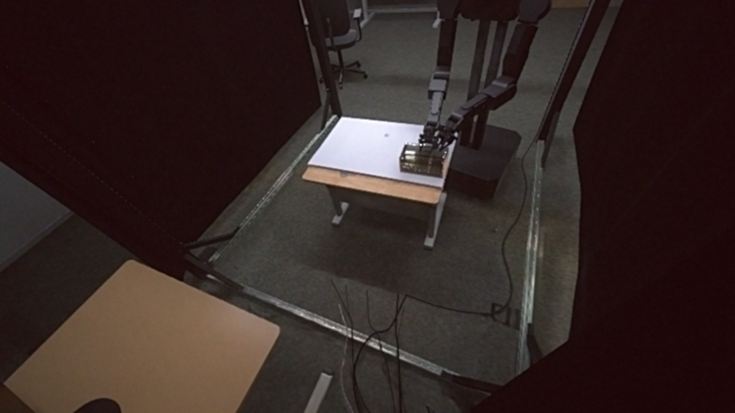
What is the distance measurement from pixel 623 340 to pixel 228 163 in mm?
2274

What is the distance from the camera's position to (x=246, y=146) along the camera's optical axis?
7.200ft

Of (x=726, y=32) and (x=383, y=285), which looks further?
(x=383, y=285)

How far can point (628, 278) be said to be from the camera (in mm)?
978

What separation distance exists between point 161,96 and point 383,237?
158.2 centimetres

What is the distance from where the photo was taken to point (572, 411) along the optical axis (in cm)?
54.7

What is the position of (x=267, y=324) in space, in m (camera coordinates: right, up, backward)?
(-0.330, -0.390, -0.902)

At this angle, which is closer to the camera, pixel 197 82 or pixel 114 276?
pixel 114 276

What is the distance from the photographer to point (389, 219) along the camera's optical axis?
2.052 metres

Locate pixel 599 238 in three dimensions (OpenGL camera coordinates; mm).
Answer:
(1119, -155, -1318)

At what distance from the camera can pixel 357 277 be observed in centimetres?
178.8

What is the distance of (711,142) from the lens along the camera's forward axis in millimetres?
712

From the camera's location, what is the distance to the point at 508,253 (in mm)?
1752

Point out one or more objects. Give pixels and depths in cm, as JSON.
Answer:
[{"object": "brown drawer box", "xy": [421, 163], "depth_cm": 139.9}, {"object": "white tabletop", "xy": [370, 148], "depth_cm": 167.1}]

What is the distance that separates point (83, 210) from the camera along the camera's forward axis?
1205 millimetres

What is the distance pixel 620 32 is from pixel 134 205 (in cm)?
297.3

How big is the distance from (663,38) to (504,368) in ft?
5.256

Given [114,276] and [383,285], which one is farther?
[383,285]
